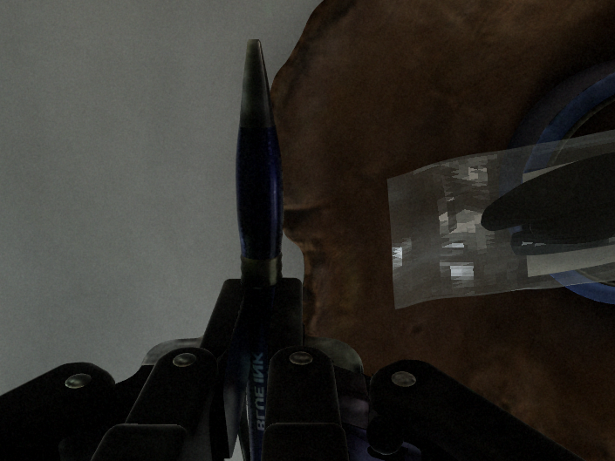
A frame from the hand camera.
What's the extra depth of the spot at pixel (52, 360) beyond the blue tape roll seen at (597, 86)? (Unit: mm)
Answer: 77
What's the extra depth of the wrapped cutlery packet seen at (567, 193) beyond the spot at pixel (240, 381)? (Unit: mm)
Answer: 59
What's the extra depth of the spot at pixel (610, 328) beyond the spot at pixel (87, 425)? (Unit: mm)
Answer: 145
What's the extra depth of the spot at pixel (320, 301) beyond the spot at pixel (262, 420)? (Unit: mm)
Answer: 49
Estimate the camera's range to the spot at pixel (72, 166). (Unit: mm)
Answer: 232
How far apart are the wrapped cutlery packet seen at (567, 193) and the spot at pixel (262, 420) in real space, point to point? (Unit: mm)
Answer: 124
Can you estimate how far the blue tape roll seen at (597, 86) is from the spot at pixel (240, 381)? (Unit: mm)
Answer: 159
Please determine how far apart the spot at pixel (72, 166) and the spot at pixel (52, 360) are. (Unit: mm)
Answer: 101
